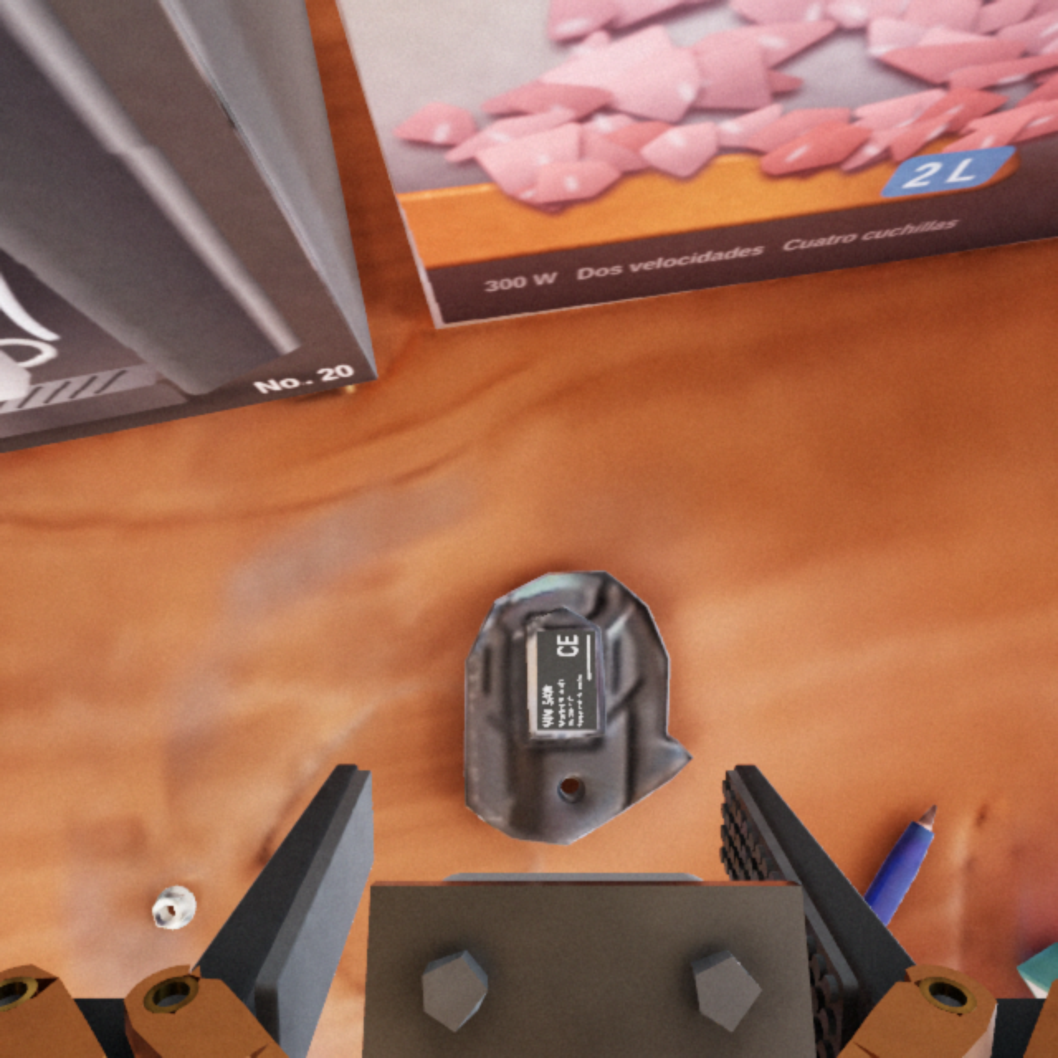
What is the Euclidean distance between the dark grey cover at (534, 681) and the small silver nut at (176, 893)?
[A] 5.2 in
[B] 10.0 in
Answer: A
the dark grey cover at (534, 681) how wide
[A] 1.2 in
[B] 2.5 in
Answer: B
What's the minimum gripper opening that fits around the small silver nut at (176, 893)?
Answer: 0.5 in
